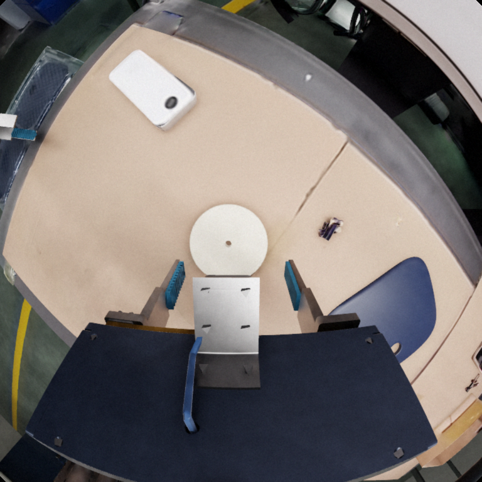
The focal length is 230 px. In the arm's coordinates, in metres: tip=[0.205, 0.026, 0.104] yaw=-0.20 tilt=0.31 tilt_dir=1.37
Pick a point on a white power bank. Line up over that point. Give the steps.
White power bank: at (157, 81)
Where the gripper would land: (236, 251)
Offset right in the image ≈ -0.113 m
Offset up in the image ≈ 0.243 m
Image right, in the arm's axes = (cos(yaw), sin(yaw)) = (cos(-0.20), sin(-0.20)) = (0.980, -0.199)
Image up, in the arm's axes = (-sin(yaw), cos(yaw)) = (0.199, 0.980)
Move = offset right × image right + offset up × image up = -0.113 × (0.980, -0.199) + 0.243 × (0.199, 0.980) = (-0.062, 0.261) m
Target = tip + move = (0.205, 0.026) + (-0.062, 0.261) = (0.143, 0.287) m
Length of the move = √((-0.062)² + 0.261²) = 0.268 m
Lined up before the move (within 0.02 m)? 0.268 ≥ 0.02, so no
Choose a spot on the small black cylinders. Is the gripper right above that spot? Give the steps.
Small black cylinders: at (326, 230)
Where the gripper would land: (236, 251)
Offset right in the image ≈ 0.123 m
Offset up in the image ≈ 0.028 m
Image right, in the arm's axes = (cos(yaw), sin(yaw)) = (cos(-0.20), sin(-0.20)) = (0.980, -0.199)
Image up, in the arm's axes = (-sin(yaw), cos(yaw)) = (0.199, 0.980)
Move = offset right × image right + offset up × image up = 0.123 × (0.980, -0.199) + 0.028 × (0.199, 0.980) = (0.126, 0.003) m
Target = tip + move = (0.205, 0.026) + (0.126, 0.003) = (0.331, 0.029) m
Length of the move = √(0.126² + 0.003²) = 0.126 m
Lined up (within 0.02 m)? 0.126 ≥ 0.02, so no
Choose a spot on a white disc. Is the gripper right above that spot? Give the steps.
White disc: at (243, 234)
Where the gripper would land: (236, 251)
Offset right in the image ≈ 0.010 m
Offset up in the image ≈ 0.022 m
Image right, in the arm's axes = (cos(yaw), sin(yaw)) = (cos(-0.20), sin(-0.20)) = (0.980, -0.199)
Image up, in the arm's axes = (-sin(yaw), cos(yaw)) = (0.199, 0.980)
Move = offset right × image right + offset up × image up = 0.010 × (0.980, -0.199) + 0.022 × (0.199, 0.980) = (0.014, 0.020) m
Target = tip + move = (0.205, 0.026) + (0.014, 0.020) = (0.219, 0.046) m
Length of the move = √(0.014² + 0.020²) = 0.024 m
Lined up (within 0.02 m)? 0.024 ≥ 0.02, so no
